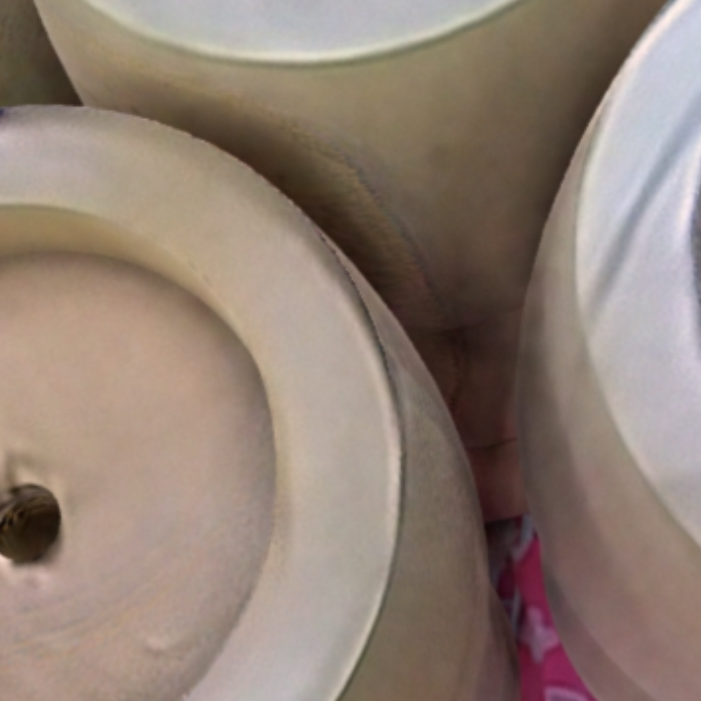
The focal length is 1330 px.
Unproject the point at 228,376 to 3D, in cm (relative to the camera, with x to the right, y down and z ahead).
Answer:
(-1.9, 0.4, 20.8)

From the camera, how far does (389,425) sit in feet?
0.601

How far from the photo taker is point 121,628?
19.8cm

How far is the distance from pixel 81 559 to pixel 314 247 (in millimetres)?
60

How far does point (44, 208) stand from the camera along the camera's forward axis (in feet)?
0.668

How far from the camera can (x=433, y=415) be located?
0.693 feet

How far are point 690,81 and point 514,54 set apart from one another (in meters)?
0.032

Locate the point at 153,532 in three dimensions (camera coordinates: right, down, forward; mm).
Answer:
(-30, 28, 202)

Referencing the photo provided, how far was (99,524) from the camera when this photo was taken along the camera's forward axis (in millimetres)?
203

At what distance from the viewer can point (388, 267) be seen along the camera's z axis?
0.266 metres

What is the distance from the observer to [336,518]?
18.0 cm

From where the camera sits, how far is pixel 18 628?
0.656ft

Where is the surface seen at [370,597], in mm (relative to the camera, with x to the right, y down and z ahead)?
(3, 33, 176)

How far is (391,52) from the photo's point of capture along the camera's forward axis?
0.671 ft
